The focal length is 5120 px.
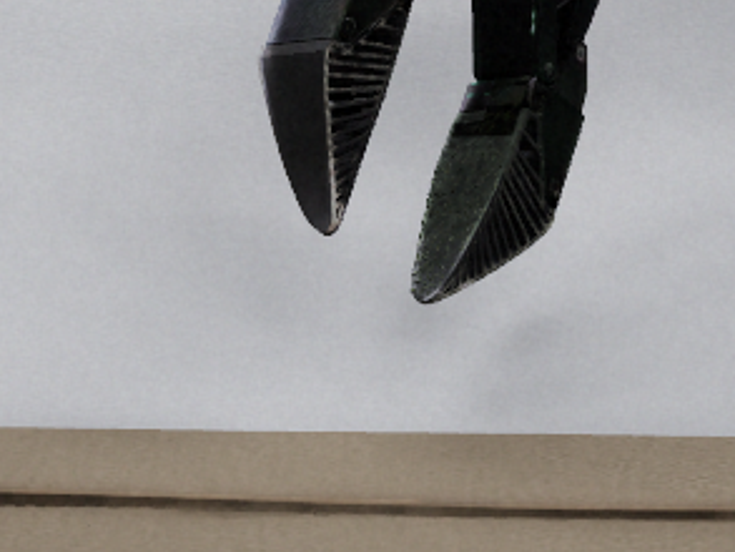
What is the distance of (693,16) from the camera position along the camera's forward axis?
167.8 centimetres

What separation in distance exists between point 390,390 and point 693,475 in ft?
0.351

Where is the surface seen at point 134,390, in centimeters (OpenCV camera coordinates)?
(-6.7, 3.3, 147.3)

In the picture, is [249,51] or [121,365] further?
[249,51]

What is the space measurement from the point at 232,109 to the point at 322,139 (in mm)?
210

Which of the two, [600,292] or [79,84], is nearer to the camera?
[600,292]

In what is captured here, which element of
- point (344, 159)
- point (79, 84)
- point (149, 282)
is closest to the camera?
point (344, 159)

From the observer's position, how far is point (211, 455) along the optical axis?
1.424 m

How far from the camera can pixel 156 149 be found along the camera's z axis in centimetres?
160.8

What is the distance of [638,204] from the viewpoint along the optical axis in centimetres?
156.3

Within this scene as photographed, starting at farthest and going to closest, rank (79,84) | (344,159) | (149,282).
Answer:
(79,84) > (149,282) > (344,159)

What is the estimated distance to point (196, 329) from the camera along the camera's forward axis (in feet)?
4.933

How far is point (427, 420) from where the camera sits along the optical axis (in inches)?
57.16

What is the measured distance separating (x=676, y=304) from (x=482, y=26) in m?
0.100

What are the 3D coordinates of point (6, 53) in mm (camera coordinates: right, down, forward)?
(-118, -72, 1672)

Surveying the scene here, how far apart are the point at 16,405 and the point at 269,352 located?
7.7 cm

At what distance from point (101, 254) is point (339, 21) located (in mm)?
158

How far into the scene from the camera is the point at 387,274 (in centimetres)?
152.9

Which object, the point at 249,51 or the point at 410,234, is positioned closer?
the point at 410,234

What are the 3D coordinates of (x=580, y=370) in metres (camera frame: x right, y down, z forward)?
(0.061, 0.027, 1.474)

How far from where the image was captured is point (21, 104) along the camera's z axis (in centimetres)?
163.9

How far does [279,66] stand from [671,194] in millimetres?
183

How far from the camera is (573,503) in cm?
139.4
